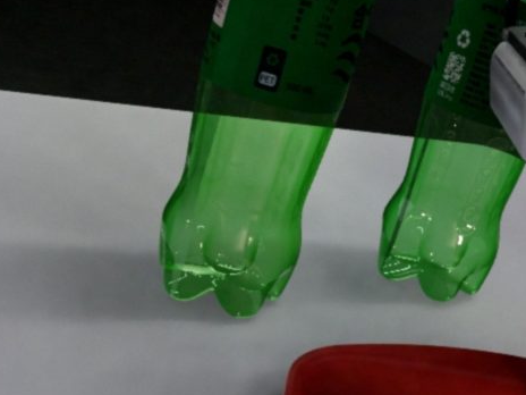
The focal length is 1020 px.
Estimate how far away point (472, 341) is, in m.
0.496
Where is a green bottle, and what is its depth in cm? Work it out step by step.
Position in the image: (238, 167)
Endpoints: (193, 111), (325, 150)
Size in pixels = √((325 − 193)² + (150 − 111)²) = 138 px
Physical size ≈ 5.8 cm
Depth = focal length × physical size / size in pixels = 1020 × 5.8 / 138 = 42.9 cm
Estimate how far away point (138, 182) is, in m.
0.560
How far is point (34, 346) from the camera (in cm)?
37.8
